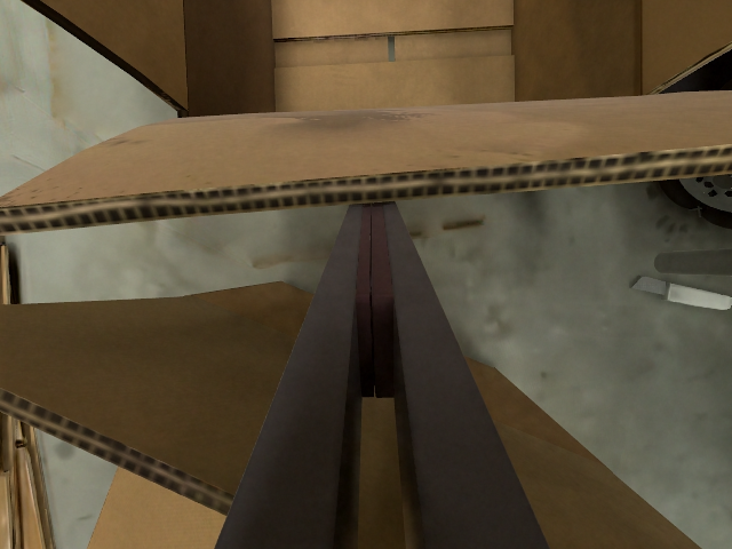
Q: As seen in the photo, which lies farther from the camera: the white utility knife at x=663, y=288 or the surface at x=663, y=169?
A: white utility knife at x=663, y=288
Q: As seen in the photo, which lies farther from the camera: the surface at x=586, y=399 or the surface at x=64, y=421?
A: surface at x=586, y=399
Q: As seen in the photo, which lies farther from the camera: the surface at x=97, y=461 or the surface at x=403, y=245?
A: surface at x=97, y=461
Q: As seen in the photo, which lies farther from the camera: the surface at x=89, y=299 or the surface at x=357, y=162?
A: surface at x=89, y=299
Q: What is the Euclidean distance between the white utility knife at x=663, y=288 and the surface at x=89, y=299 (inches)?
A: 28.8
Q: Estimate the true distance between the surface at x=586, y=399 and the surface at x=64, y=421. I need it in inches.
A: 19.8
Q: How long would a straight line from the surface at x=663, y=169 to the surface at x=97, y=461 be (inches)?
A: 24.9
